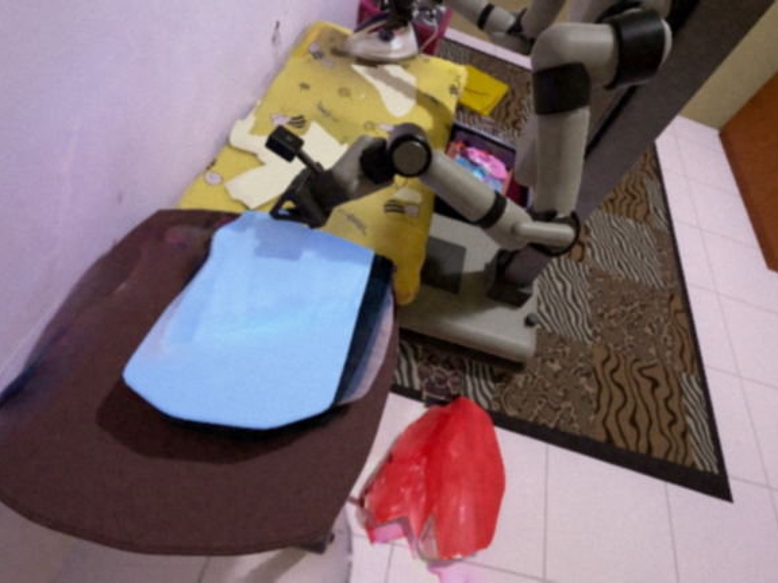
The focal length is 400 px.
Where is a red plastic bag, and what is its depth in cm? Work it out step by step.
Position in the image: (453, 459)
Edge pixels: (414, 534), (492, 422)
Size in the image = √((492 − 414)² + (534 − 422)²) = 136 px
Actual size ≈ 37.4 cm
Depth = focal length × actual size ÷ size in the image = 400 × 37.4 ÷ 136 = 110.0 cm
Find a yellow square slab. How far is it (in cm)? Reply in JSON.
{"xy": [476, 100], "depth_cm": 223.0}
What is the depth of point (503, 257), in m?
1.250
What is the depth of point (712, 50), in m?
0.669
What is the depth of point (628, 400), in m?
1.475
